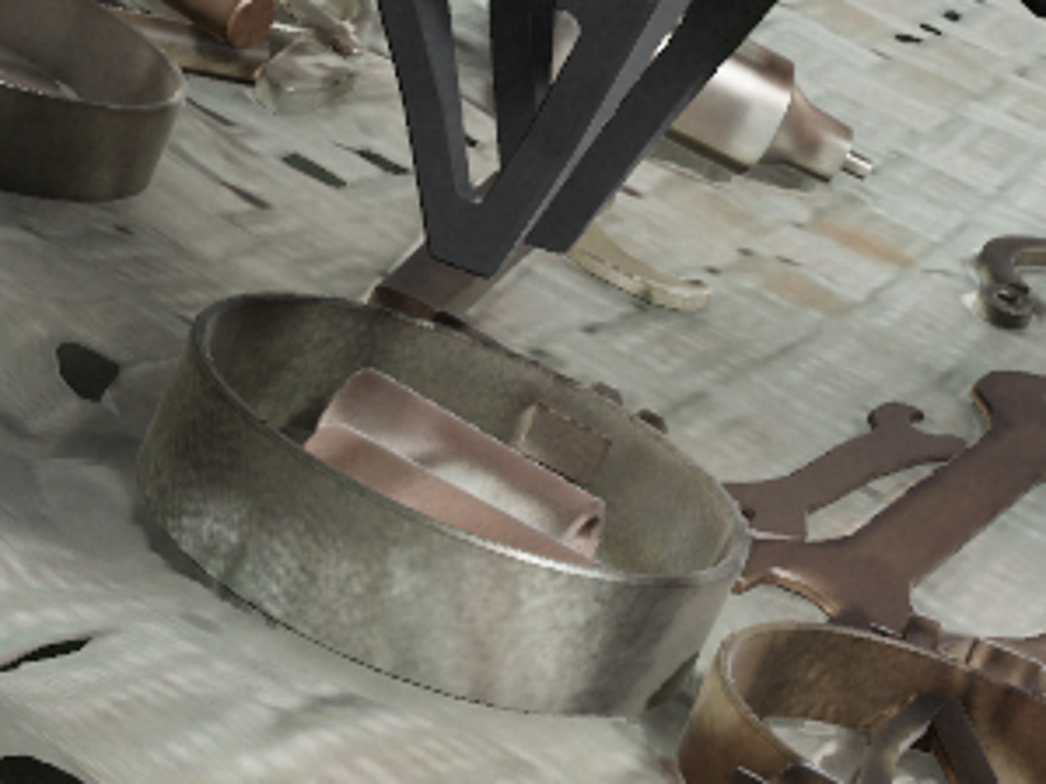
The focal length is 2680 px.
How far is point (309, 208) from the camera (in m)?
0.780
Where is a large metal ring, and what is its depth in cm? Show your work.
Location: (687, 540)
Opposite edges: (168, 383), (713, 625)
Apparent size = √((713 − 168)² + (625 − 383)²) = 596 px
True size ≈ 12.4 cm
Depth = focal length × true size / apparent size = 2680 × 12.4 / 596 = 55.8 cm
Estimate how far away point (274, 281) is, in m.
0.725
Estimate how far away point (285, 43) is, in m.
0.870
